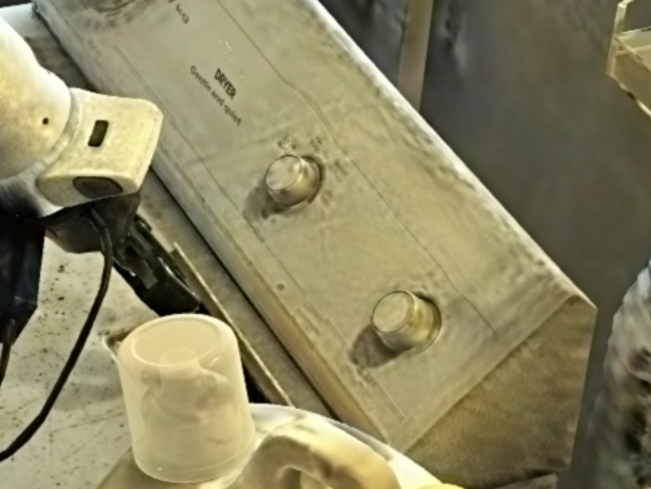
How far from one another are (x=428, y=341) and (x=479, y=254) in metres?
0.07

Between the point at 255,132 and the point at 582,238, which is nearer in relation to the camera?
the point at 255,132

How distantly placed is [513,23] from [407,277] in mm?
571

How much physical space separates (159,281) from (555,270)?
27.1 cm

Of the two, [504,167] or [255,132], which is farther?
[504,167]

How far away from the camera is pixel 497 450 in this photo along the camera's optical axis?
5.392ft

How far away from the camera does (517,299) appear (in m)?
1.61

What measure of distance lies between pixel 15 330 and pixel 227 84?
1.260ft

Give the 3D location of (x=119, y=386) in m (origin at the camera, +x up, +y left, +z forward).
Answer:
(-0.104, 0.150, 1.727)

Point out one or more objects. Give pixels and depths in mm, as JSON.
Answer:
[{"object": "translucent measuring cup", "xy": [189, 406], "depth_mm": 1205}]

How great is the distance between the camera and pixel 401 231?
5.574 ft

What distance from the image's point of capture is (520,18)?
2.17 metres

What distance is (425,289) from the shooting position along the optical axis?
1.66m

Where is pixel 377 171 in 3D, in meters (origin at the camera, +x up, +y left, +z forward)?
(0.054, -0.038, 1.742)

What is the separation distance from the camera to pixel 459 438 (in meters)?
1.62

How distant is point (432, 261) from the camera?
1.67m

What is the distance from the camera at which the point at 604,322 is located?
2147 mm
